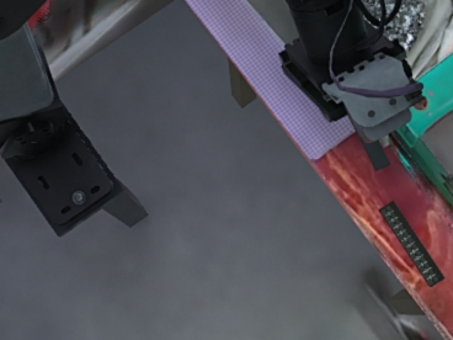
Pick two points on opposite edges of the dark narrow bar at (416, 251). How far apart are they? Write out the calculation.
Real size ≈ 9.3 cm
Opposite edges: (386, 205), (437, 283)
Size in the image = √((437 − 386)² + (283 − 205)²) = 93 px
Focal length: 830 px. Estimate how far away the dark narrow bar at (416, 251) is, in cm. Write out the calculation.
Distance = focal length × real size / size in the image = 830 × 9.3 / 93 = 83.0 cm
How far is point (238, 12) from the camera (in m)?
0.859
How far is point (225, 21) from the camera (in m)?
0.858
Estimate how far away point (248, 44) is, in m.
0.856
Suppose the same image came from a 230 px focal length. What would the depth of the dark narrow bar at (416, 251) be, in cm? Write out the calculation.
Distance = focal length × real size / size in the image = 230 × 9.3 / 93 = 23.0 cm
